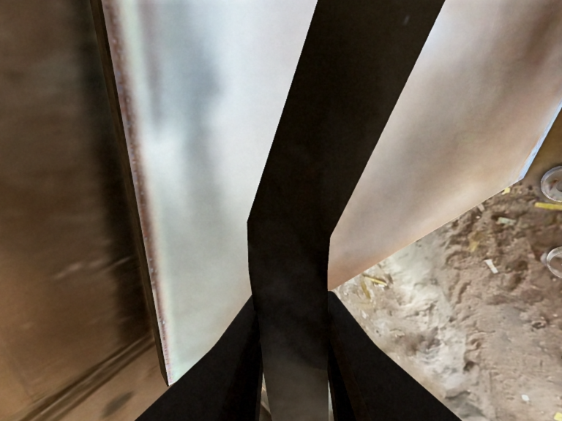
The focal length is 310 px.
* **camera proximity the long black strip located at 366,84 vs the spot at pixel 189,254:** the long black strip located at 366,84
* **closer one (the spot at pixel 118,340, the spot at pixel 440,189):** the spot at pixel 118,340
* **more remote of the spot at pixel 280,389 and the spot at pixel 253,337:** the spot at pixel 280,389
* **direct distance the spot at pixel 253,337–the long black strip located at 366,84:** 7 cm
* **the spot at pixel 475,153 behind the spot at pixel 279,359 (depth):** 36 cm
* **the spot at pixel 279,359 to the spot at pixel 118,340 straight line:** 22 cm
